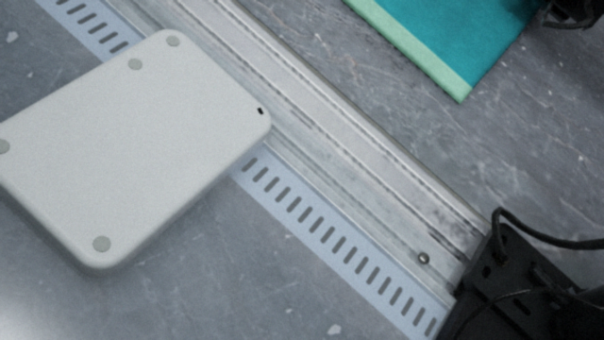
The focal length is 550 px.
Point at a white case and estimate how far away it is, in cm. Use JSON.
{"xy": [109, 194], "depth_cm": 32.2}
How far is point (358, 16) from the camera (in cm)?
52.5
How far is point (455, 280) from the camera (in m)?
0.420
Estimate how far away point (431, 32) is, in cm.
54.7
